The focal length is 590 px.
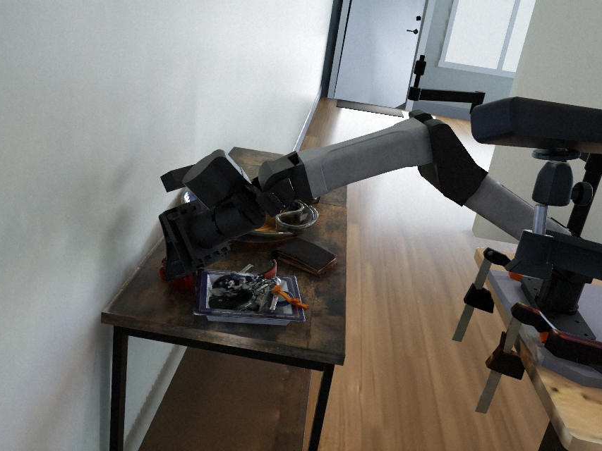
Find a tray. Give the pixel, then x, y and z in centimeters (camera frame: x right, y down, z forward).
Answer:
(293, 311), at (-1.2, 12.8, 87.1)

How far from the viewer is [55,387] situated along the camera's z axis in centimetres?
71.7

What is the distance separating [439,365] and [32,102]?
192.2 centimetres

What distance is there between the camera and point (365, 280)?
9.054 feet

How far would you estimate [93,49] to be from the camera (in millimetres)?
672

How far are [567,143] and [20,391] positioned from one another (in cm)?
58.8

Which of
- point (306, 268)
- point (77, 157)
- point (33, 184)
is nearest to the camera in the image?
point (33, 184)

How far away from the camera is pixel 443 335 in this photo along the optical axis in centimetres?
240.0

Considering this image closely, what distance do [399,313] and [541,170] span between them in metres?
2.074

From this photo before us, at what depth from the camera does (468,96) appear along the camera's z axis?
4.532 feet

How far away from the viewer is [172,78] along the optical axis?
1010 millimetres

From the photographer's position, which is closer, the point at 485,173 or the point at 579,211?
the point at 485,173

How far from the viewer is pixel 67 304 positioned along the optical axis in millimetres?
713

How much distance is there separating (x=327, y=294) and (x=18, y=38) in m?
0.628

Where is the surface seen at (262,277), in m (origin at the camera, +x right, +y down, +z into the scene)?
(-0.060, 0.082, 0.928)

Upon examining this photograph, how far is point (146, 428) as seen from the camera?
122.9 centimetres

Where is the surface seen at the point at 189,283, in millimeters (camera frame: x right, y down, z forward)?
(-177, 92, 926)

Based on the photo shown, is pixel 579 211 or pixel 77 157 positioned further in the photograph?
pixel 579 211
